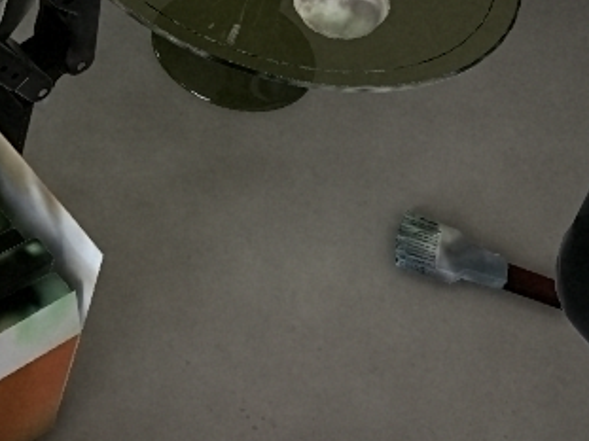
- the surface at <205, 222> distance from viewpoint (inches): 25.1
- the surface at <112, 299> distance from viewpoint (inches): 23.0
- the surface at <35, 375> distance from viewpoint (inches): 18.0
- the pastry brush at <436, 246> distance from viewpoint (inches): 26.3
